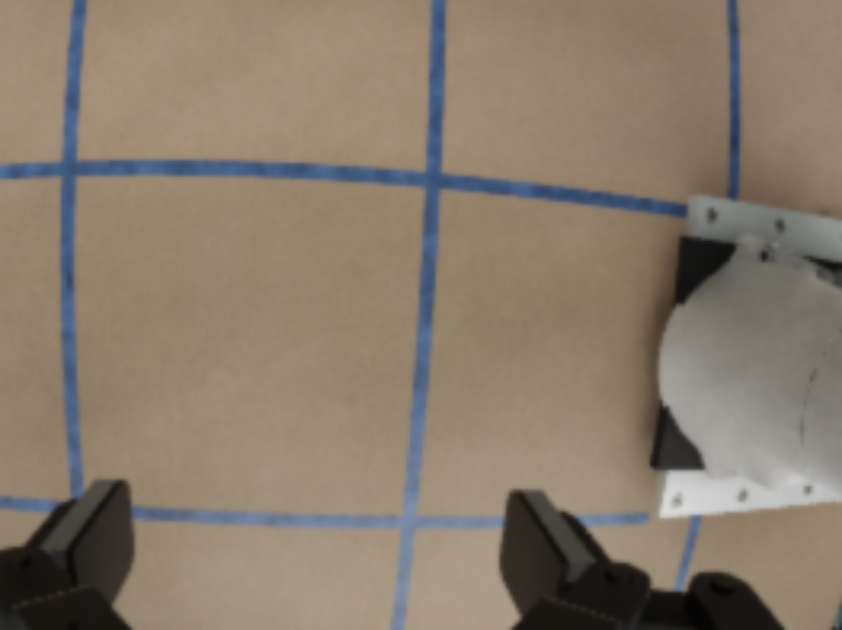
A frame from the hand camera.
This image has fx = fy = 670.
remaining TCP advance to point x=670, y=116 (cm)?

Still 30.9 centimetres.

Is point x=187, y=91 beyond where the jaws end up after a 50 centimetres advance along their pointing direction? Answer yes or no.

no

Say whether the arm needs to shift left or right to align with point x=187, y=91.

Should be left.

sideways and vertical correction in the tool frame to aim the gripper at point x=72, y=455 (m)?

Move 0.177 metres left and 0.093 metres down.

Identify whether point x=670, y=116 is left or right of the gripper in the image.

Going by the photo, right.

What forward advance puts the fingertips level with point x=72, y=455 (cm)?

Still 28.4 centimetres.

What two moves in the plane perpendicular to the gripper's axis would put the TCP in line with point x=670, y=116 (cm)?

It's 25.3 centimetres right and 15.4 centimetres up in the gripper's frame.

